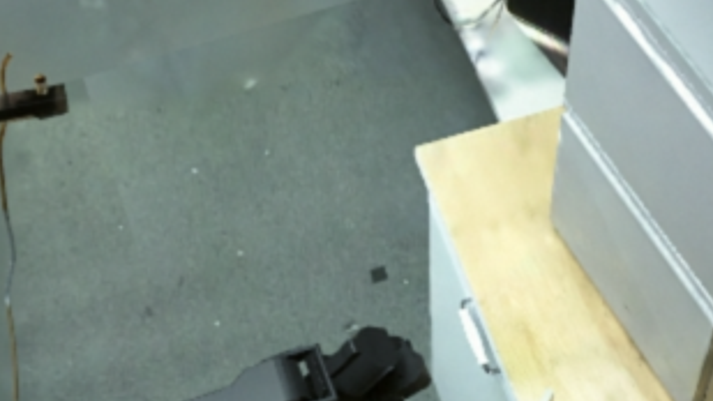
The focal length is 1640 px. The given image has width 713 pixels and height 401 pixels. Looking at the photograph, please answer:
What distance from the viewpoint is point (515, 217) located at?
2523mm

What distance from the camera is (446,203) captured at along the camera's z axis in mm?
2541

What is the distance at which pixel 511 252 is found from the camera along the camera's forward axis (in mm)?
2489

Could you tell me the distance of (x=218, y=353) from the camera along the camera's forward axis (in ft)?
11.200

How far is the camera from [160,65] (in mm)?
3839

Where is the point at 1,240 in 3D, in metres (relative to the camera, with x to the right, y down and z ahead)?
(-0.771, 0.087, 3.585)

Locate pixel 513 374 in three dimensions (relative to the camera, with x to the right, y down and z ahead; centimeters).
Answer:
(22.7, 25.2, 237.5)

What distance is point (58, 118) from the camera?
3.763 metres

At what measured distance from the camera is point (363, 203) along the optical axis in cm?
360.5

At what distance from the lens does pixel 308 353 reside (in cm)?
191.0

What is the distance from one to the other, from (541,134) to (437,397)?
2.933 feet

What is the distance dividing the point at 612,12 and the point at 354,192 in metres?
1.708

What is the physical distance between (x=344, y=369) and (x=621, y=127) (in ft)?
1.615

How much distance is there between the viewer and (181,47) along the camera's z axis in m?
3.868

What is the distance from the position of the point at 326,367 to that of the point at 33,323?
1.709m

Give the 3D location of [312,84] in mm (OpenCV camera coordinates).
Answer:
(-102, -270, 3794)

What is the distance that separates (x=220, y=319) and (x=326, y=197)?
1.226 ft
